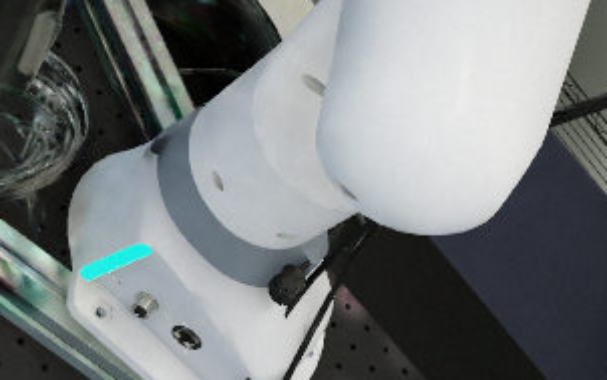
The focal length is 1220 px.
Prompt: please estimate depth for the surface at column 7, row 29
I need it in millimetres. Number only.
Response: 875

Prompt: please estimate depth for the surface at column 358, row 276
I need it in millimetres. Number only.
Response: 1083

Prompt: please estimate depth for the surface at column 505, row 65
I need it in millimetres. Number only.
Response: 545

Prompt: please estimate depth for the surface at column 565, row 234
I need it in millimetres. Number only.
Response: 1736

